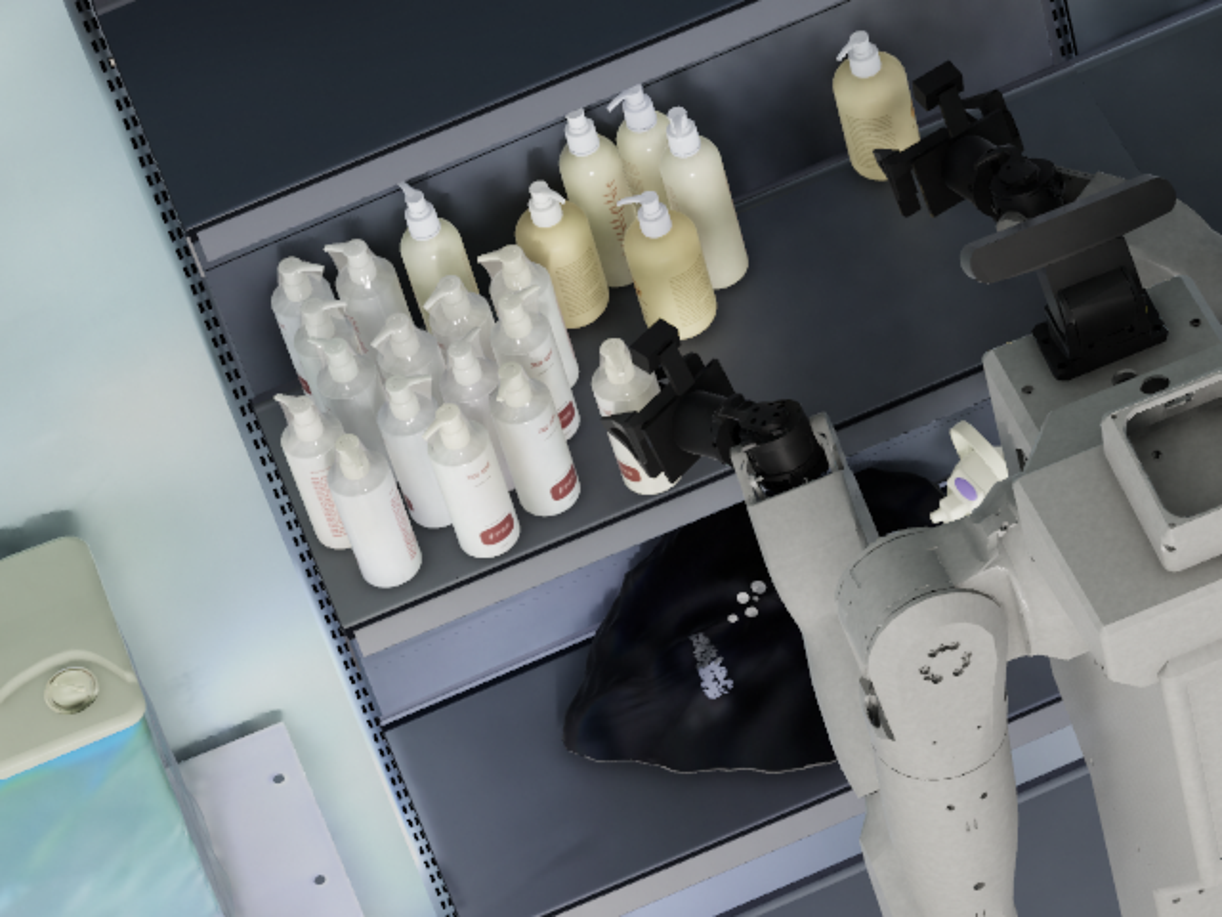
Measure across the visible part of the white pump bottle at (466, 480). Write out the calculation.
Real span ~ 5.8 cm
Opposite edges: (441, 490), (500, 469)
Span in pixels = sqrt((500 - 441)**2 + (490 - 469)**2) = 63 px
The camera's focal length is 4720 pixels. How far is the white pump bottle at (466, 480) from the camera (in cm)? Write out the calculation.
Depth = focal length * real span / span in pixels = 4720 * 5.8 / 63 = 434.5 cm
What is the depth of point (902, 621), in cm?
376.0
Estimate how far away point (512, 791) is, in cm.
488.6
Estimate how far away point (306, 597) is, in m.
4.841
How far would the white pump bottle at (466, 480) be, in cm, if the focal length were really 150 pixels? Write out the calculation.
Depth = focal length * real span / span in pixels = 150 * 5.8 / 63 = 13.8 cm
